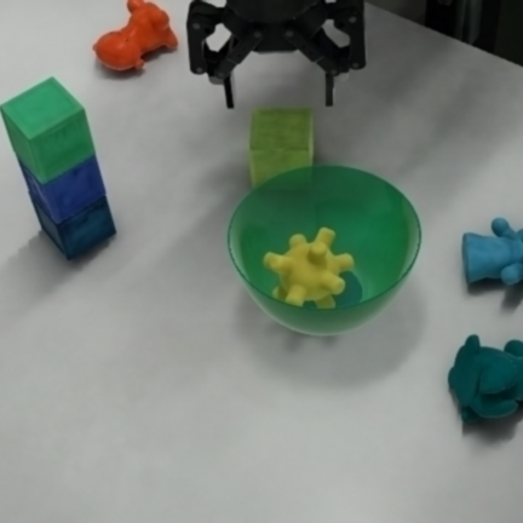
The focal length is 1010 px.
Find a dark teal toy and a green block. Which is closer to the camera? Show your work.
Dark teal toy: at (495, 383), depth ~ 73.1 cm
Green block: at (67, 139), depth ~ 83.9 cm
Depths: 73.1 < 83.9
Closer to the camera: dark teal toy
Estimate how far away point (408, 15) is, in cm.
216.1
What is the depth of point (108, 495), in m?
0.788
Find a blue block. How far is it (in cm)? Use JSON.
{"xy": [68, 185], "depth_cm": 87.6}
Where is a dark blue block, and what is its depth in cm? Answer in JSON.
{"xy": [65, 237], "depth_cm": 91.6}
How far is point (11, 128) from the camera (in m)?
0.850
